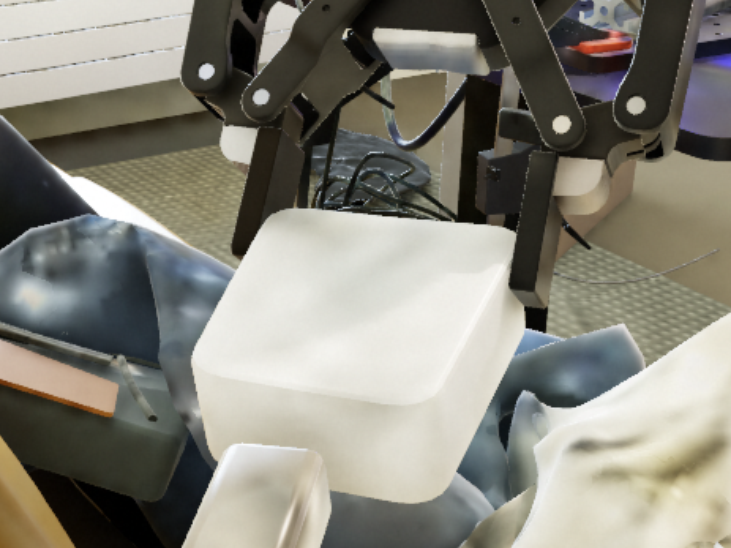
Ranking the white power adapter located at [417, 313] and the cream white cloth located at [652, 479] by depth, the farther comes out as the cream white cloth.
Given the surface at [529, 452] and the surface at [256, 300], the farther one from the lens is the surface at [529, 452].
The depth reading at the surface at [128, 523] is 73.2 cm.
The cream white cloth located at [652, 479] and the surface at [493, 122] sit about 67.8 cm from each other.
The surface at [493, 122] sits 115.6 cm from the camera.
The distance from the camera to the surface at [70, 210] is 69.0 cm.
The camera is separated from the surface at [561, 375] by 60.4 cm.
